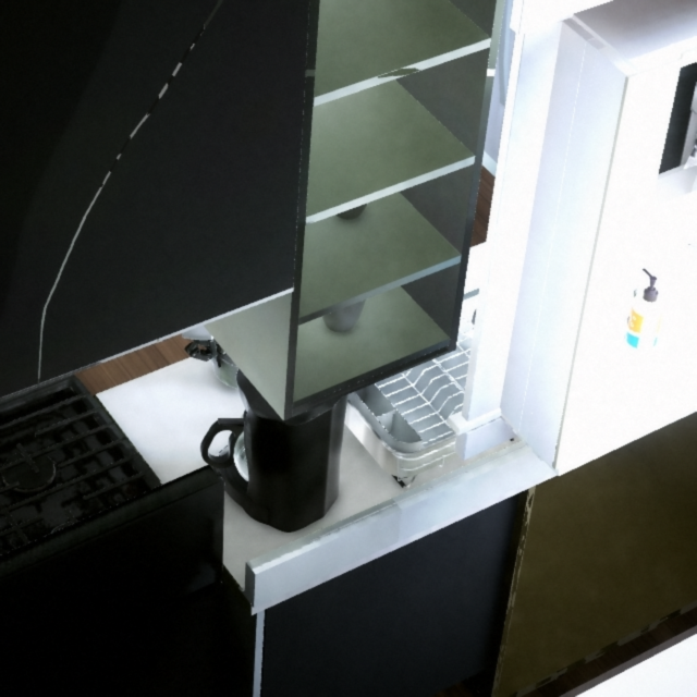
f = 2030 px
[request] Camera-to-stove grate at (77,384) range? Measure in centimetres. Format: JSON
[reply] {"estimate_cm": 424}
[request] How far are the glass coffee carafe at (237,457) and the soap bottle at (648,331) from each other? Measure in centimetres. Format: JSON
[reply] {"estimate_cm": 85}
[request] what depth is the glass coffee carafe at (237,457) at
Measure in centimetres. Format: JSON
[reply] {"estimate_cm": 401}
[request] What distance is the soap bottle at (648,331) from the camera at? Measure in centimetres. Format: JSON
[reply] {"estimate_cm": 403}
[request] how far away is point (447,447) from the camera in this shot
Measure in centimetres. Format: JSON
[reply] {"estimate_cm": 406}
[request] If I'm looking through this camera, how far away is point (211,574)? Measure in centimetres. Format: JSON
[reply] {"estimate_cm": 391}
